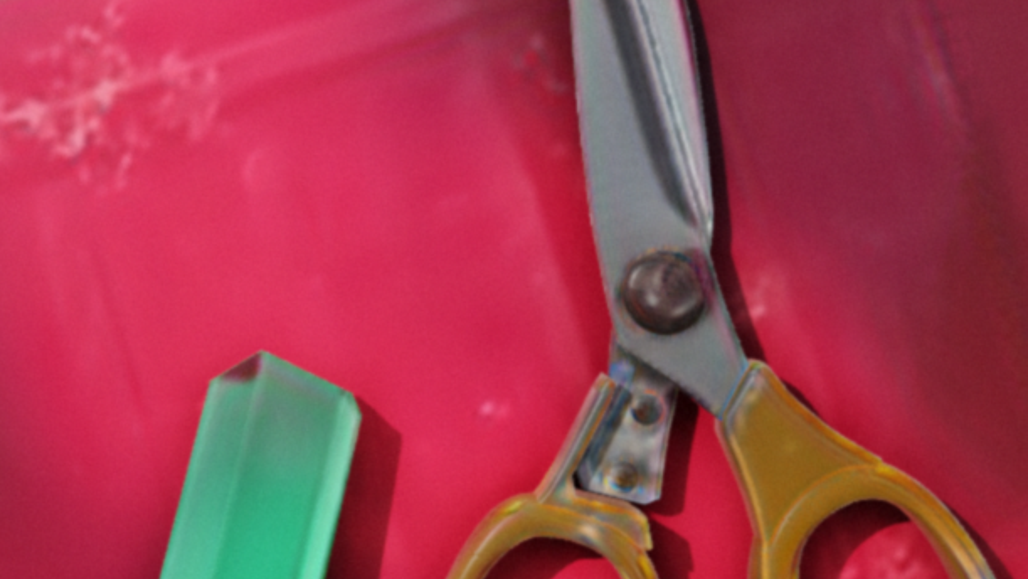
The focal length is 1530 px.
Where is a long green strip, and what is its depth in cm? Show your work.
Location: (238, 514)
Endpoints: (180, 499), (334, 538)
Apparent size = √((334 − 180)² + (538 − 499)²) = 159 px
Real size ≈ 2.8 cm
Depth = focal length × real size ÷ apparent size = 1530 × 2.8 ÷ 159 = 26.9 cm
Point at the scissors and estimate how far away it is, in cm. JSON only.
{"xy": [662, 283], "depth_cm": 26.5}
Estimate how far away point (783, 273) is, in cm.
27.6
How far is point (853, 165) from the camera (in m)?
0.276
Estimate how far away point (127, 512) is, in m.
0.274
